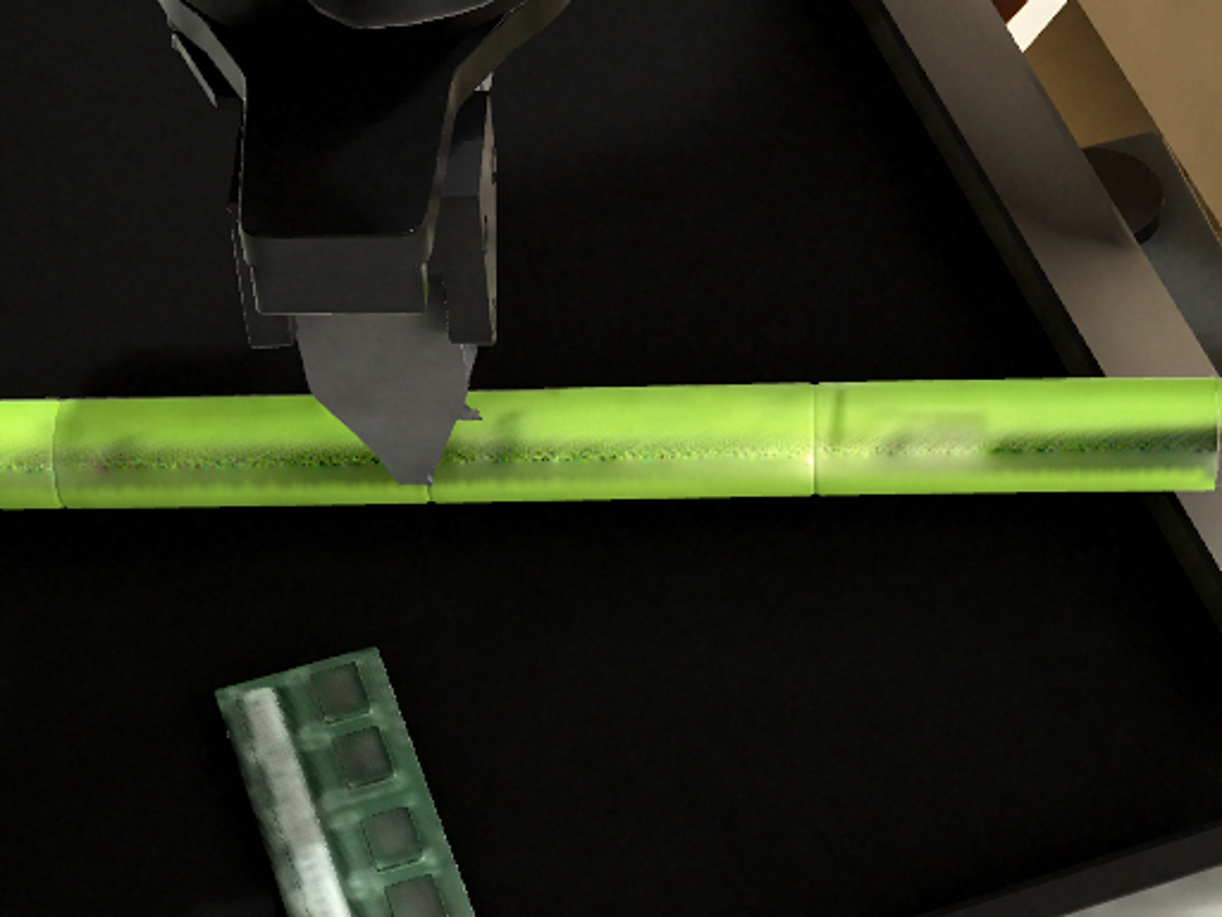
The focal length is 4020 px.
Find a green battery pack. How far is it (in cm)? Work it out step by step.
Location: (161, 459)
Edges: (610, 387), (611, 498)
Span in pixels = √((611 − 610)² + (498 − 387)²) = 111 px
Physical span ≈ 1.9 cm
Distance = focal length × physical span ÷ span in pixels = 4020 × 1.9 ÷ 111 = 68.8 cm
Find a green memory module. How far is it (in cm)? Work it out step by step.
Location: (359, 803)
Edges: (260, 831), (424, 777)
Span in pixels = √((424 − 260)² + (831 − 777)²) = 173 px
Physical span ≈ 2.8 cm
Distance = focal length × physical span ÷ span in pixels = 4020 × 2.8 ÷ 173 = 65.1 cm
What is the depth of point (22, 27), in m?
0.801
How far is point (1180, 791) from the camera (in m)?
0.654
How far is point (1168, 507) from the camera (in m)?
0.680
